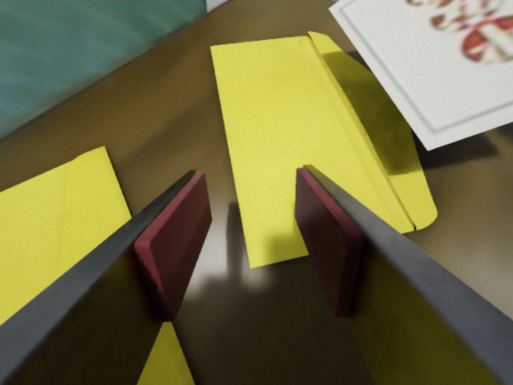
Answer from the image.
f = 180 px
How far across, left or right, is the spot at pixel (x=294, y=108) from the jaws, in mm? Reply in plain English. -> Roughly 37 mm right for the spot at pixel (x=294, y=108).
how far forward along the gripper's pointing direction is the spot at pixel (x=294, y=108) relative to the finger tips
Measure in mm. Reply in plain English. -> 99 mm along the approach axis.
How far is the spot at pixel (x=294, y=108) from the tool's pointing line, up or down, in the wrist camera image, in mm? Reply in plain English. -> 35 mm up in the tool frame.
